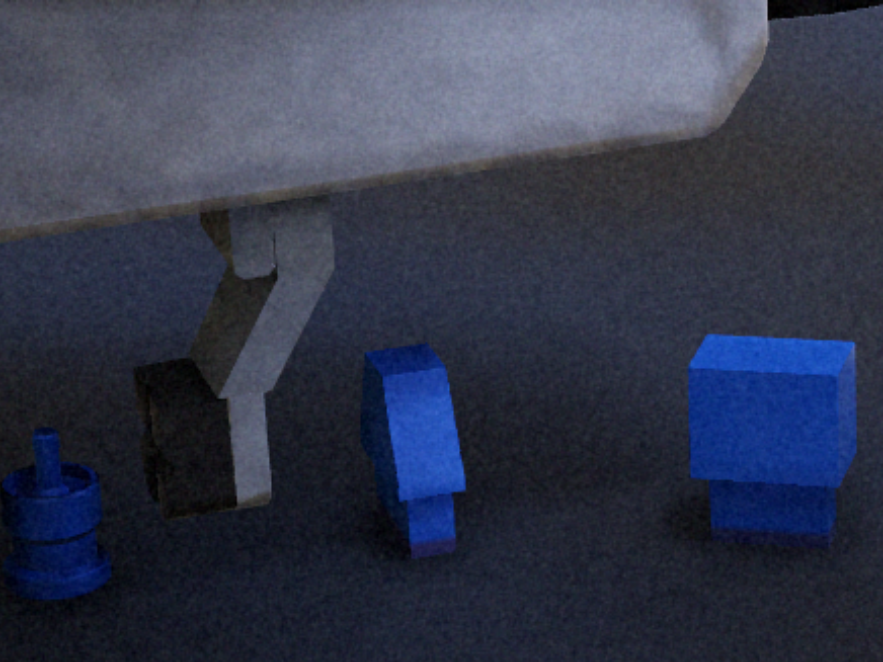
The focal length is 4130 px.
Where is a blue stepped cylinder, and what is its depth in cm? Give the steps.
Pixel: (69, 567)
Edges: (52, 427), (57, 600)
Size in pixels = sqrt((57 - 52)^2 + (600 - 427)^2) = 173 px
True size ≈ 2.4 cm
Depth = focal length * true size / size in pixels = 4130 * 2.4 / 173 = 57.3 cm
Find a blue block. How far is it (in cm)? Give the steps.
Pixel: (402, 444)
Edges: (393, 348), (429, 556)
Size in pixels = sqrt((429 - 393)^2 + (556 - 348)^2) = 211 px
True size ≈ 2.9 cm
Depth = focal length * true size / size in pixels = 4130 * 2.9 / 211 = 56.8 cm
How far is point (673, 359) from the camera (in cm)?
63.6
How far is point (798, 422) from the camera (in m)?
0.561
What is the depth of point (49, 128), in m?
0.525
